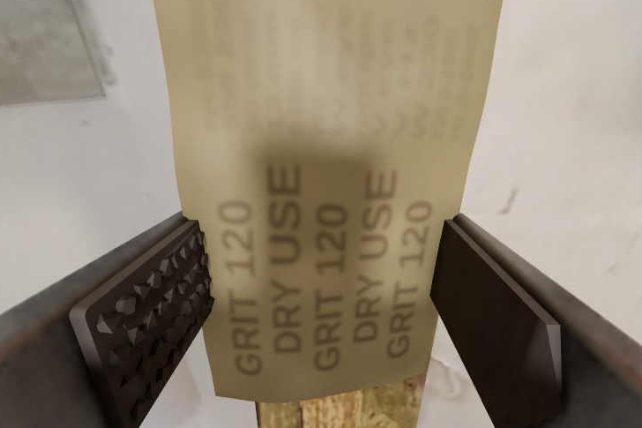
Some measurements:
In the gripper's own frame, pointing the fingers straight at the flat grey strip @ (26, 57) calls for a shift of 3.8 in left and 2.0 in up.
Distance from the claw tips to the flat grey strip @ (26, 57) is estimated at 4.6 in.
